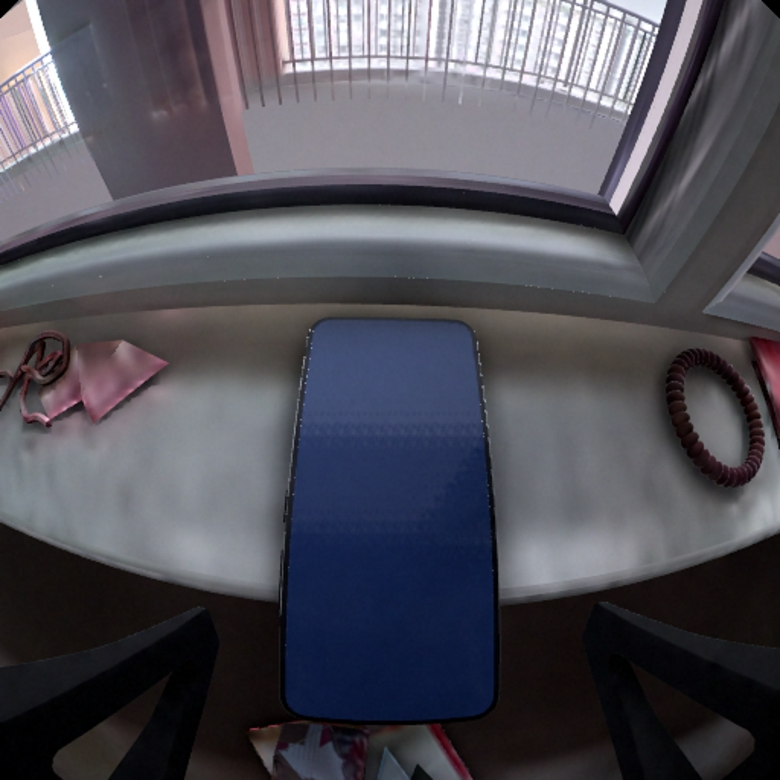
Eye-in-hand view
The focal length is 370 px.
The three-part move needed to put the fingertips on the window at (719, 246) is sixteen centimetres right, twelve centimetres up and six centimetres forward.
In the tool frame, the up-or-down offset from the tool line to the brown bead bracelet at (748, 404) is four centimetres up.
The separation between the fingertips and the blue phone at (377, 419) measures eight centimetres.
